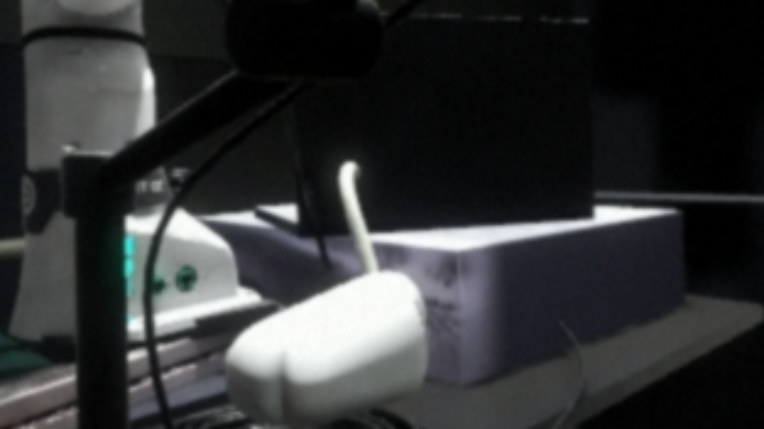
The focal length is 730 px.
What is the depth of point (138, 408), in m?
0.580
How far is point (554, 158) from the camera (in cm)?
84.0
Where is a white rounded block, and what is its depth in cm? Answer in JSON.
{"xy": [348, 371], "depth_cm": 51.1}
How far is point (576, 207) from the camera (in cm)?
84.8
